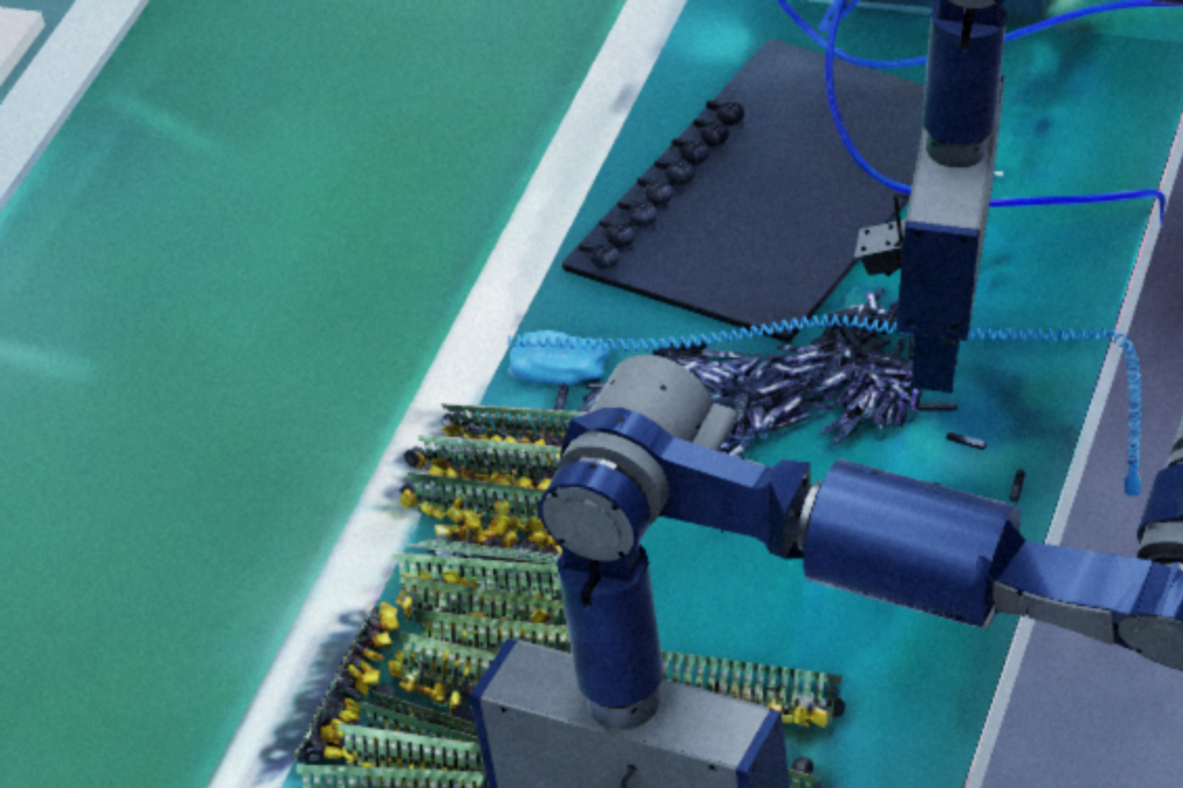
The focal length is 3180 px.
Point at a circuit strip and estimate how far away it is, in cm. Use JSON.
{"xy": [341, 682], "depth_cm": 195.0}
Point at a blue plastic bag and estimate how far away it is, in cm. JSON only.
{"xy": [542, 362], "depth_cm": 214.1}
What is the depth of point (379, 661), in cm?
197.9
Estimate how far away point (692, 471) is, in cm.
149.9
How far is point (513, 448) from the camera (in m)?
2.06
